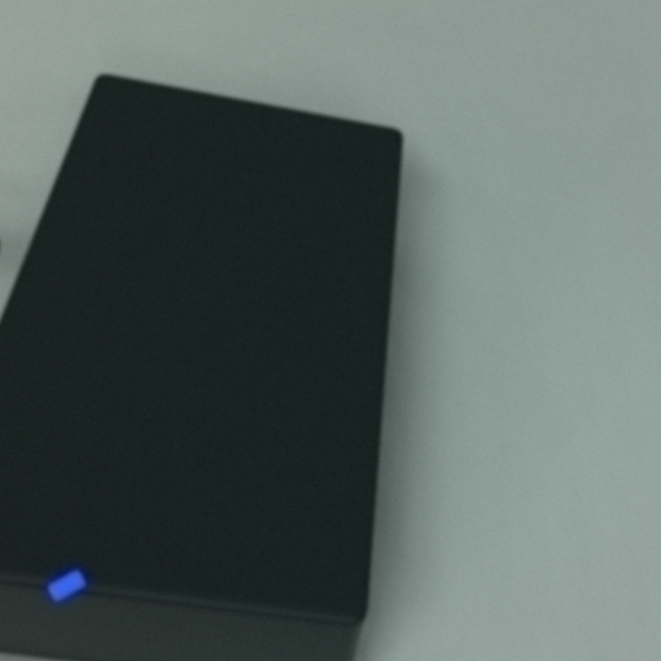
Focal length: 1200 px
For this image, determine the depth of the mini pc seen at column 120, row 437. ~33.9cm
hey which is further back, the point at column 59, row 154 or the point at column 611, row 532 The point at column 59, row 154
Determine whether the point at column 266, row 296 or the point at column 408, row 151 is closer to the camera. The point at column 266, row 296
